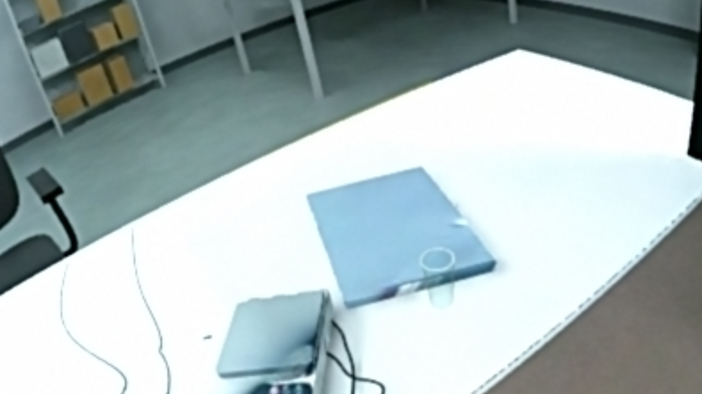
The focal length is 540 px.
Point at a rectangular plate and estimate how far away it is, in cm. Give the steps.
Position in the image: (287, 318)
Opposite edges: (224, 340), (320, 329)
Size in pixels = sqrt((320 - 224)^2 + (340 - 329)^2) = 97 px
Physical size ≈ 12.2 cm
Depth = focal length * physical size / size in pixels = 540 * 12.2 / 97 = 67.9 cm
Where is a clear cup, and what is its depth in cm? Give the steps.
Position in the image: (444, 282)
Opposite edges: (437, 248), (437, 308)
Size in pixels = 308 - 248 = 60 px
Physical size ≈ 7.7 cm
Depth = focal length * physical size / size in pixels = 540 * 7.7 / 60 = 69.3 cm
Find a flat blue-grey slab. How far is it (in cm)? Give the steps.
Position in the image: (369, 245)
Opposite edges: (326, 252), (462, 216)
Size in pixels = sqrt((462 - 326)^2 + (252 - 216)^2) = 141 px
Physical size ≈ 21.4 cm
Depth = focal length * physical size / size in pixels = 540 * 21.4 / 141 = 82.0 cm
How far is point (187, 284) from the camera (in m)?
0.847
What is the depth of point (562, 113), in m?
1.056
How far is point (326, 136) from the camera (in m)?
1.166
